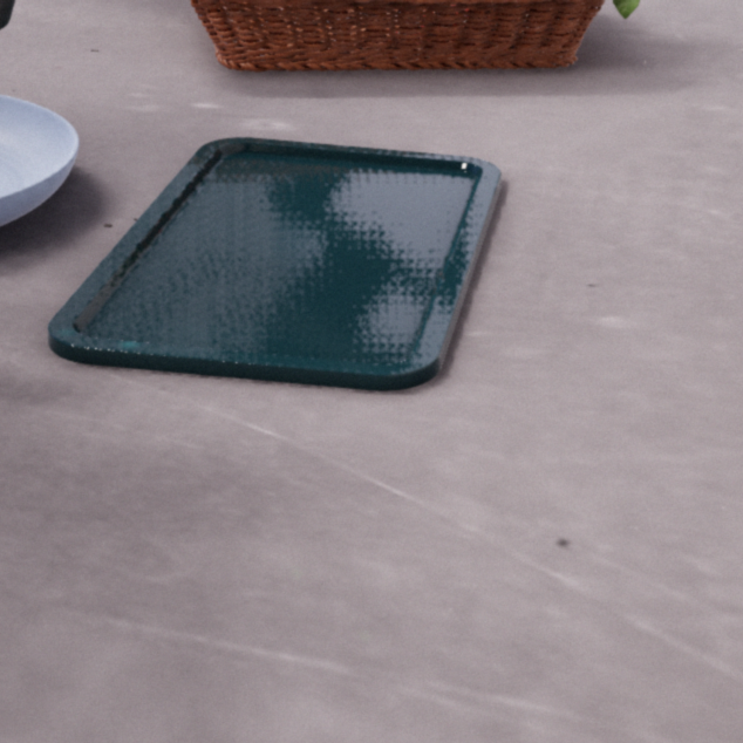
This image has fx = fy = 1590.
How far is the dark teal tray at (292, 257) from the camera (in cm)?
73.3
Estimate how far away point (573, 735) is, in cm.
46.4
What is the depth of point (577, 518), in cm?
56.8
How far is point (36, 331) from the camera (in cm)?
66.9
